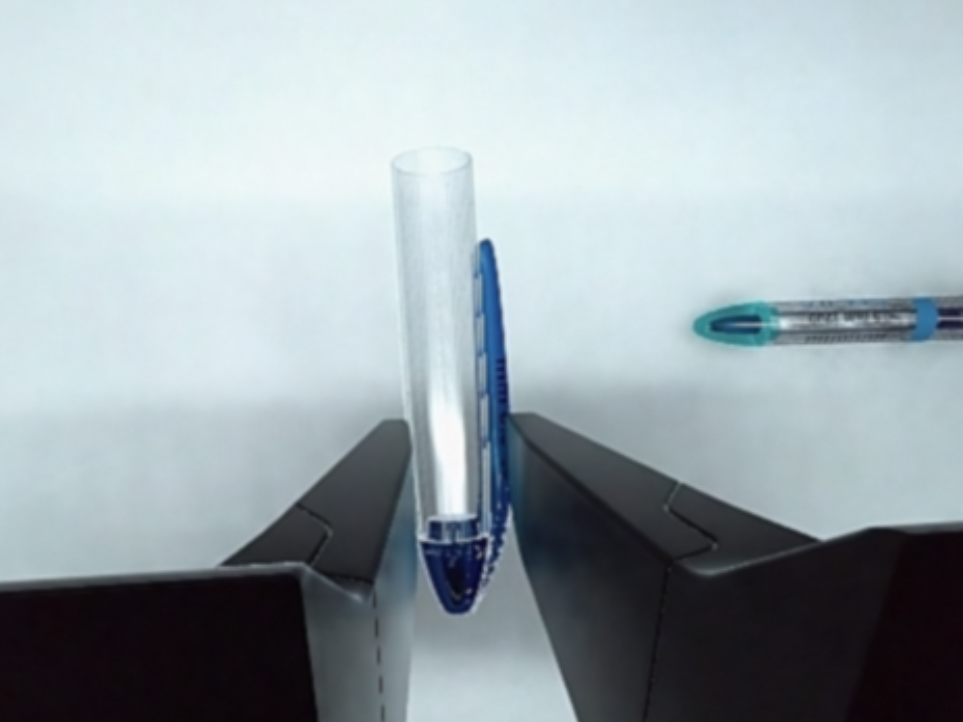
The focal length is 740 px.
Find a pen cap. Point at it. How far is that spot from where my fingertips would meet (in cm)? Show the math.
Where the fingertips would meet: pixel (448, 451), depth ≈ 11.0 cm
Pen cap: pixel (455, 415), depth ≈ 9.9 cm
Ahead = object depth − fingertip depth = 9.9 − 11.0 = -1.1 cm
Right of the fingertips ≈ 0.1 cm
Down from the fingertips ≈ -0.5 cm
Distance = √(ahead² + right² + down²) = √((-1.1)² + 0.1² + (-0.5)²) = 1.2 cm
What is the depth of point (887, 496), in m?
0.172
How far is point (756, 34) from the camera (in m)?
0.163
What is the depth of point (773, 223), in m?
0.166
